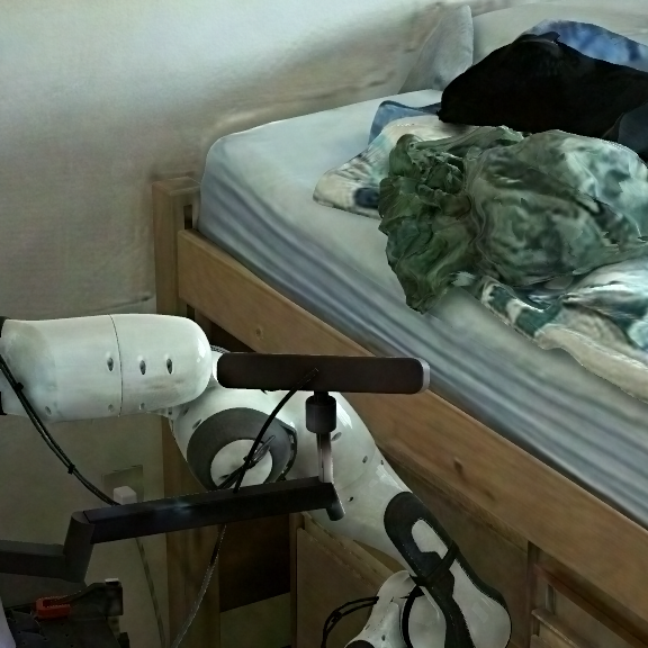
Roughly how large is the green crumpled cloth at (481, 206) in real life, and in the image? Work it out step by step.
Real size ≈ 34.6 cm
Edges: (382, 232), (646, 165)
Size in the image = √((646 − 382)² + (232 − 165)²) = 272 px
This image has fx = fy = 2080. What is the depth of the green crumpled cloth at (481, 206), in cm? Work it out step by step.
Distance from the camera = focal length × real size ÷ size in the image = 2080 × 34.6 ÷ 272 = 264.6 cm
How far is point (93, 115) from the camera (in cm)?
312.3
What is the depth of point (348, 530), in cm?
239.2
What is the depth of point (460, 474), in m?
2.587
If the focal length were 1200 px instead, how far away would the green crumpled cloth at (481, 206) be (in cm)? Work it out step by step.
Distance from the camera = focal length × real size ÷ size in the image = 1200 × 34.6 ÷ 272 = 152.6 cm
